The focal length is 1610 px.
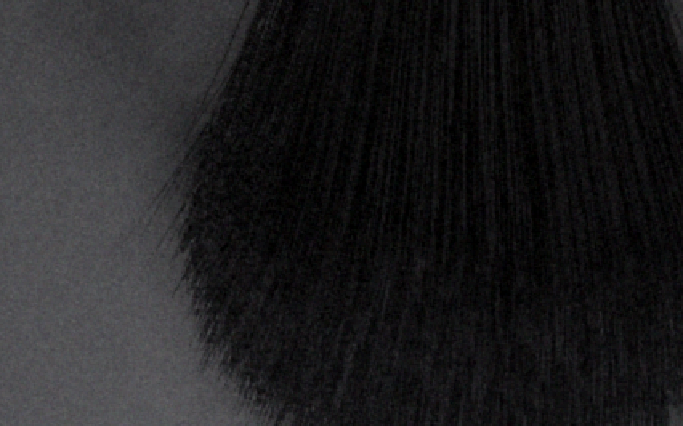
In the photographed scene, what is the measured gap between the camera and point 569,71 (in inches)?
3.39

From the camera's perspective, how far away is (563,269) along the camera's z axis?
0.086 m

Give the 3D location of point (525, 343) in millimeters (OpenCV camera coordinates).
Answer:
(10, 7, 87)

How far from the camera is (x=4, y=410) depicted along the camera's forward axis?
12.3cm

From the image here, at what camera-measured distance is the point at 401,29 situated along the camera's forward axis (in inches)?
3.32

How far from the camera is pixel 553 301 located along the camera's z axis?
0.087 m

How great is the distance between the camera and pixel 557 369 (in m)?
0.091

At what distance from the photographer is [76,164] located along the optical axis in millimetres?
115

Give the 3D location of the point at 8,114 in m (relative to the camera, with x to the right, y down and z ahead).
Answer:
(-0.023, -0.007, 0.114)

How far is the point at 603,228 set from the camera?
0.285ft
